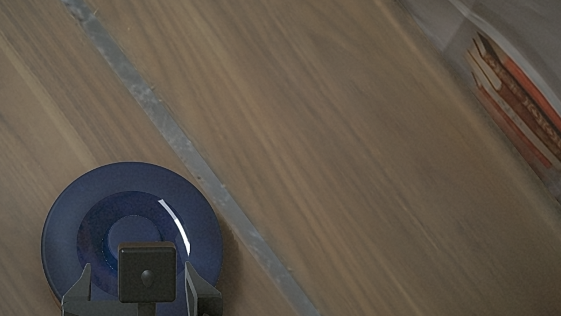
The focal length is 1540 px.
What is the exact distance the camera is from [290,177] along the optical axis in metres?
1.43

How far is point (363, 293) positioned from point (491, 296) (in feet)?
0.39

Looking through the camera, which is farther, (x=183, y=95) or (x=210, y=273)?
(x=183, y=95)

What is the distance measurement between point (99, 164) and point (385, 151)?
0.27m

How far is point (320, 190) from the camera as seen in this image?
1.43 m

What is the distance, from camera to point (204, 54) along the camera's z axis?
1.46 metres

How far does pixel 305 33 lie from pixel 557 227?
0.30m

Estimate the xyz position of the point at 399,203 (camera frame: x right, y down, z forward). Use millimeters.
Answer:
(110, 42, 1433)

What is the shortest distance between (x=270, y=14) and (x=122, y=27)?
0.14 m

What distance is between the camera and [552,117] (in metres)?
1.41

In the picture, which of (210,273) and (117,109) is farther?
(117,109)

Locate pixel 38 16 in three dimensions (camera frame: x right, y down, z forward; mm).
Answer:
(-227, -133, 1447)

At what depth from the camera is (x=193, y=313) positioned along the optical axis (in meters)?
1.24

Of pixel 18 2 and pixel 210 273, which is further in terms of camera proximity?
pixel 18 2

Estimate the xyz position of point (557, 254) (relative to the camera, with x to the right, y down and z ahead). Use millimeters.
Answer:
(257, 89, 1438)

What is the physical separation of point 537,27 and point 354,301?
0.29 metres

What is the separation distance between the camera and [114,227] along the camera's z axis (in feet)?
4.32

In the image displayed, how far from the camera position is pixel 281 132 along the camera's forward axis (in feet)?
4.73

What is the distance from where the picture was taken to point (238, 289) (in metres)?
1.38

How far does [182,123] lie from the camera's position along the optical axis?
1.43 metres

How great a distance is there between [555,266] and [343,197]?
0.679ft
